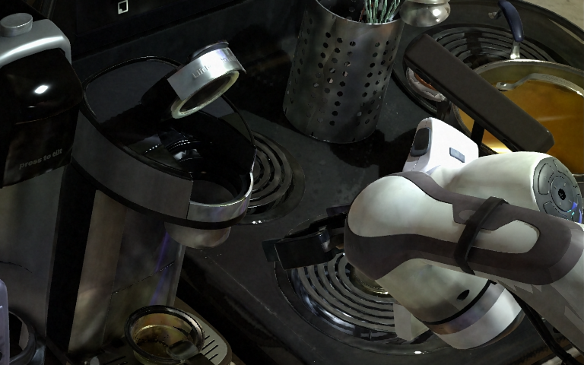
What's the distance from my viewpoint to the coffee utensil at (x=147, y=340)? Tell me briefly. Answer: The depth at the coffee utensil at (x=147, y=340) is 2.46 meters.
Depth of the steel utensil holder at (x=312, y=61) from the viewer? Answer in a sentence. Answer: The z-distance from the camera to the steel utensil holder at (x=312, y=61) is 2.70 meters.
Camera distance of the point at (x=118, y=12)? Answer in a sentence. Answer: The camera is separated from the point at (x=118, y=12) by 2.59 meters.
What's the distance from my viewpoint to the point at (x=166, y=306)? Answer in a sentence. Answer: Along the camera's viewing axis, the point at (x=166, y=306) is 2.45 meters out.
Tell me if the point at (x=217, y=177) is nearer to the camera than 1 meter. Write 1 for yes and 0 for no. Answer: 0
